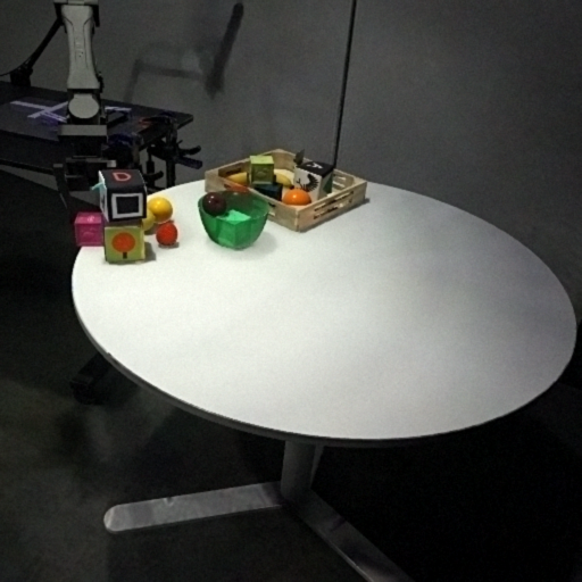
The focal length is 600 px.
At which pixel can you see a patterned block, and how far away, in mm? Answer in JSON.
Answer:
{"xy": [129, 238], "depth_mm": 1173}

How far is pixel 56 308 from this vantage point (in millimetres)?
2303

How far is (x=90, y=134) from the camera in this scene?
3.821ft

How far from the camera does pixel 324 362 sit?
98.5cm

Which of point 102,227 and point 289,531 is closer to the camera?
point 102,227

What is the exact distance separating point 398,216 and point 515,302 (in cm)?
40.8

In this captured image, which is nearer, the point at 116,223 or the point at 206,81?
the point at 116,223

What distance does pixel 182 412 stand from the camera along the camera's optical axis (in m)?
1.89

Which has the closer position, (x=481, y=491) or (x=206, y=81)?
(x=481, y=491)

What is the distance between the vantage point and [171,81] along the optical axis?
249.4 cm

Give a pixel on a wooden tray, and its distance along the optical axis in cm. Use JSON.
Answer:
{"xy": [356, 189], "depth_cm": 150.7}

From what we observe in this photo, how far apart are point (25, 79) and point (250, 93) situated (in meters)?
0.80

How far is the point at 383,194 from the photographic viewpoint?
160.6 cm

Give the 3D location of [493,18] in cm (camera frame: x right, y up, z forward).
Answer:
(60.2, 80.8, 179.1)

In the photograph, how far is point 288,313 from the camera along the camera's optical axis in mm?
1096

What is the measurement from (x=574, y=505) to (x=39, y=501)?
146.3 cm

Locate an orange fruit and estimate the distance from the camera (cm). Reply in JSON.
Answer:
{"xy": [305, 198], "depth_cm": 138.3}

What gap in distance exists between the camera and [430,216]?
151.2 centimetres

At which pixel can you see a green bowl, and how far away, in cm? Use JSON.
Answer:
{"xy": [250, 204], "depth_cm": 133.7}

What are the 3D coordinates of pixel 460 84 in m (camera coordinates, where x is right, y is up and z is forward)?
(0.540, 0.655, 1.918)

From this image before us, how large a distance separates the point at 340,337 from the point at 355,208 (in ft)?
1.82
